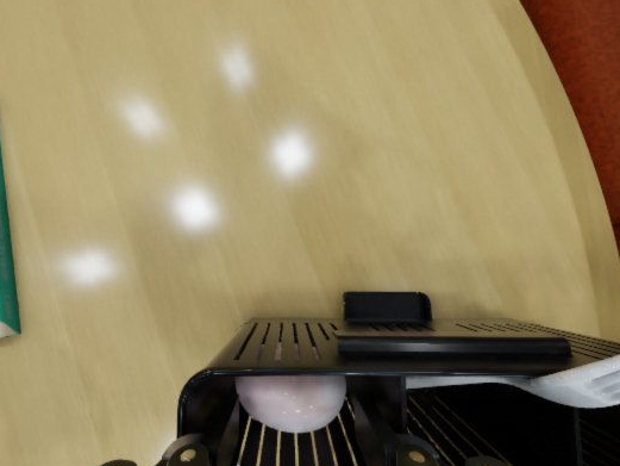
Measured from the camera, the spot at 402,200 is 9 inches away.
The distance from the camera to the spot at 76,116 is 8 inches.
The camera sees the spot at 24,145 at a depth of 8 inches.
